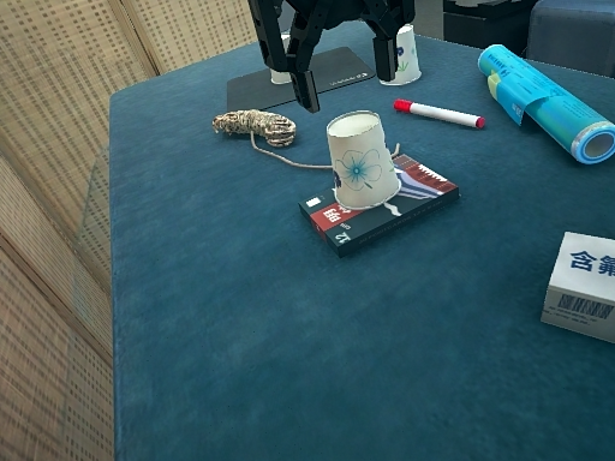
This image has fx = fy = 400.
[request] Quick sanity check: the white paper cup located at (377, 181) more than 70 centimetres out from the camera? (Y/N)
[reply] N.
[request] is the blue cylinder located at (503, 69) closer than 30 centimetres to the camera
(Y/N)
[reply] N.
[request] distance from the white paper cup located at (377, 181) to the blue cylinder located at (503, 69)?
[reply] Approximately 30 centimetres.
